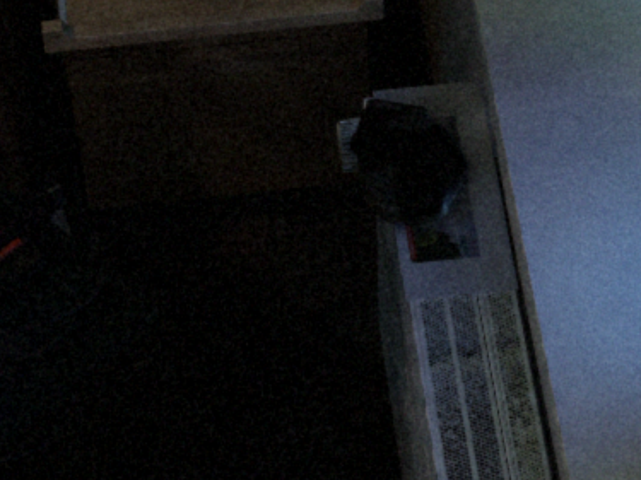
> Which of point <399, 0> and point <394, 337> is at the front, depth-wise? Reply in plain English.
The nearer to the camera, of point <399, 0> and point <394, 337>, is point <394, 337>.
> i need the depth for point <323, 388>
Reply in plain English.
In this image, the depth of point <323, 388> is roughly 339 centimeters.
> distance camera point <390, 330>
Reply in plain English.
Relative to the camera, point <390, 330> sits at a depth of 303 centimeters.
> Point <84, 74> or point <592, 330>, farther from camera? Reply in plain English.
Between point <84, 74> and point <592, 330>, the one lying at greater depth is point <84, 74>.
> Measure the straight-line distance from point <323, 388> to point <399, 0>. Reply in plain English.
Between point <323, 388> and point <399, 0>, the distance is 72 centimeters.
